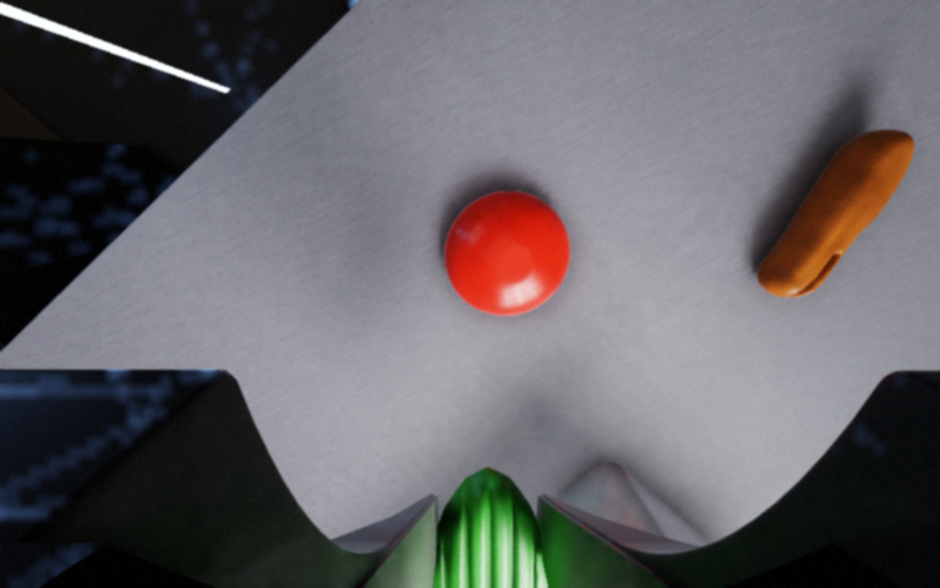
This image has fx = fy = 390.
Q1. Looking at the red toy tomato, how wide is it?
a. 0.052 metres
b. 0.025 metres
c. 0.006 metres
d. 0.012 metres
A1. a. 0.052 metres

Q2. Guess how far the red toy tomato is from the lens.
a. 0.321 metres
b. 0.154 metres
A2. b. 0.154 metres

